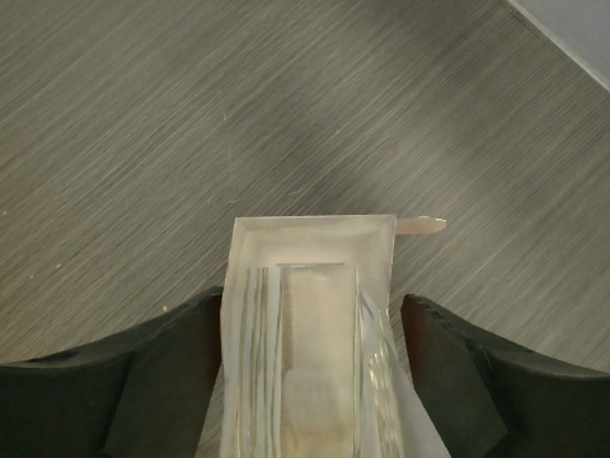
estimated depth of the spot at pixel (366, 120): 27.9 centimeters
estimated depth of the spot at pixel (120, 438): 7.6 centimeters
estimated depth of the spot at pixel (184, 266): 27.5 centimeters
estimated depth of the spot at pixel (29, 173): 29.9 centimeters
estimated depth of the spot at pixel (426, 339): 11.5 centimeters
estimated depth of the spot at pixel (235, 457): 13.0 centimeters
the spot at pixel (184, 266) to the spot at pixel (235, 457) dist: 16.8 centimeters
